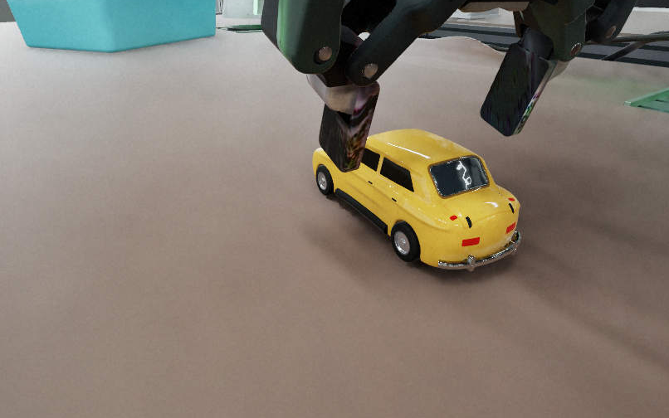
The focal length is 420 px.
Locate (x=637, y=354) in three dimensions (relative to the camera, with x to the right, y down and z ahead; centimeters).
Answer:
(9.2, 4.4, 13.3)

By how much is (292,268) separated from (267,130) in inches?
7.12

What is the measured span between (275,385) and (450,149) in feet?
0.369

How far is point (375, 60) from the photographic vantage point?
125 millimetres

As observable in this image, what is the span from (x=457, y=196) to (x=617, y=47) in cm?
125.8

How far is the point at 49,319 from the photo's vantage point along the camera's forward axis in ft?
0.458

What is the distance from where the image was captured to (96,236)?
185 millimetres

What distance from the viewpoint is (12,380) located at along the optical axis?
118mm

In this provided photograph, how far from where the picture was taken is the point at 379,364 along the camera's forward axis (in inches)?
4.99

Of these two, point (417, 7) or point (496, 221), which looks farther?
point (496, 221)

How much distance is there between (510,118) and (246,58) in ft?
1.750

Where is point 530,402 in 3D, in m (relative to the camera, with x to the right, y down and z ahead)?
(0.053, 0.052, 0.117)

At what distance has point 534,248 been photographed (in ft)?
0.600

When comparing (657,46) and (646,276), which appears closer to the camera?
(646,276)

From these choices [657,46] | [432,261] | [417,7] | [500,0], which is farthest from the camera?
[657,46]

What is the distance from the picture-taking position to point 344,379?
0.399 feet

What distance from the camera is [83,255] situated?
0.565 feet
